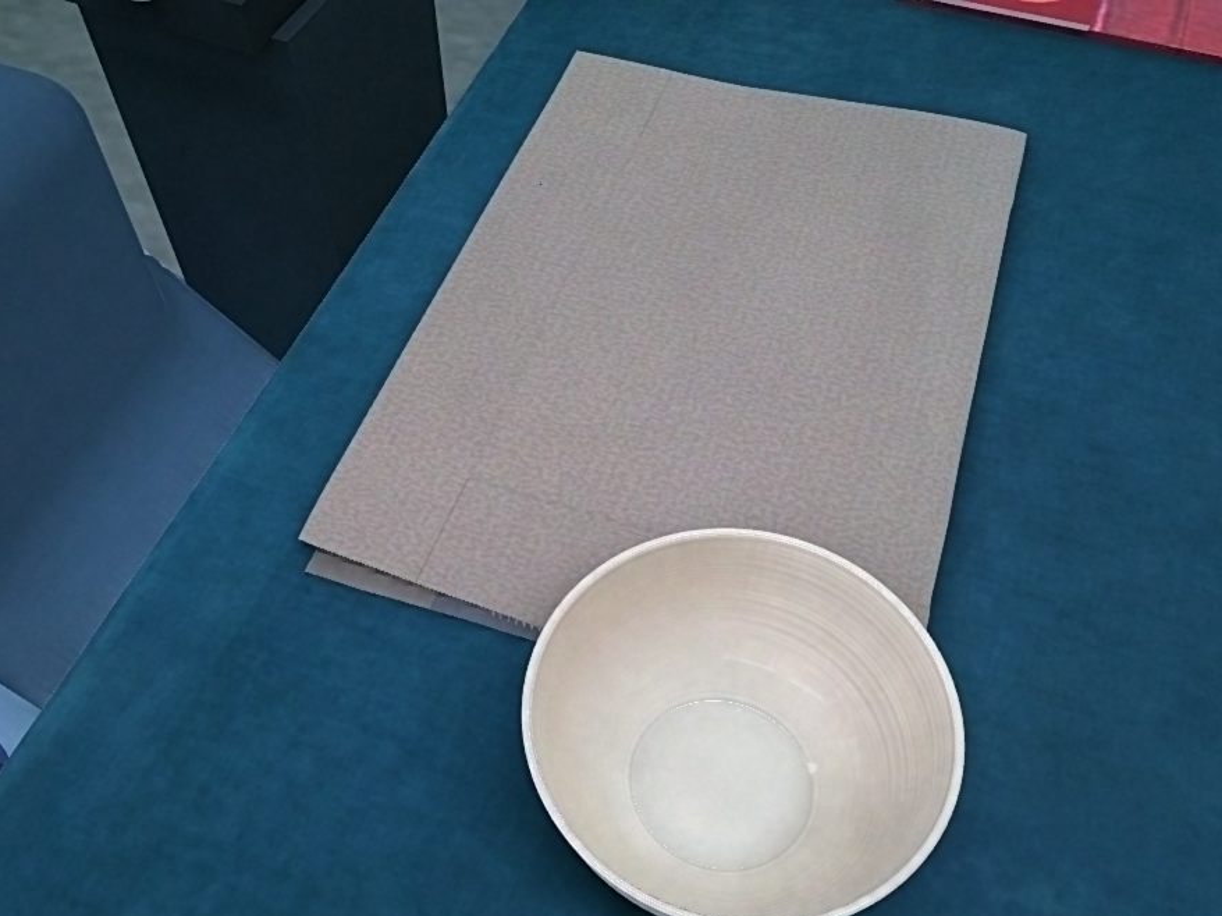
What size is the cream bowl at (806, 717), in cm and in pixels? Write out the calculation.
True span ≈ 11.7 cm
Edge pixels: (587, 575), (898, 886)
Apparent span = √((898 − 587)² + (886 − 575)²) = 440 px
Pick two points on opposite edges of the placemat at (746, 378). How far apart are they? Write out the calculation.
True span ≈ 21.2 cm
Edge pixels: (424, 313), (966, 424)
Apparent span = √((966 − 424)² + (424 − 313)²) = 553 px
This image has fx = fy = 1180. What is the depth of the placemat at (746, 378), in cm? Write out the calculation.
Depth = focal length × true span ÷ apparent span = 1180 × 21.2 ÷ 553 = 45.2 cm
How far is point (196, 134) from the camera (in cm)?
68.3
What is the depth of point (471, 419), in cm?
44.7
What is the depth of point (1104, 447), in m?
0.428
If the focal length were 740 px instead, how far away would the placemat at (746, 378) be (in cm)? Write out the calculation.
Depth = focal length × true span ÷ apparent span = 740 × 21.2 ÷ 553 = 28.4 cm
